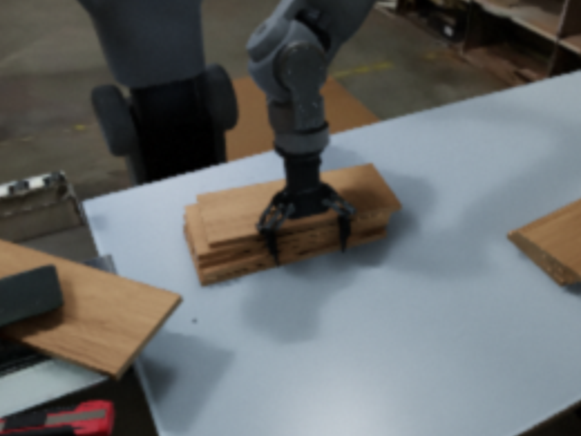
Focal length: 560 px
How far is the point at (222,81) from where the picture was taken?
A: 24.5 inches
B: 46.8 inches
B
Quick one: depth of the point at (108,278)?
A: 7.5 inches
B: 54.5 inches
C: 14.6 inches
D: 28.2 inches
D
For the point at (217,209) and the point at (103,421), whose distance to the camera is larger?
A: the point at (103,421)
B: the point at (217,209)
B
how far away is the point at (103,421) from the point at (99,296)
A: 6.7 inches
B: 13.0 inches
A
i need the depth for the point at (327,39)
A: 55.4 inches
B: 28.9 inches
C: 106.2 inches
B
depth of the point at (99,296)
A: 14.6 inches
B: 27.2 inches
B
